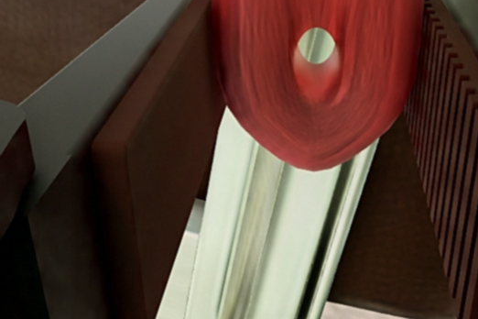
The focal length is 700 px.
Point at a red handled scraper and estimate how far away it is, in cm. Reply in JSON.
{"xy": [380, 5], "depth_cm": 9.7}
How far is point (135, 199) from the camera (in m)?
0.063
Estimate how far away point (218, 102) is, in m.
0.115
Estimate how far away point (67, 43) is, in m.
0.203
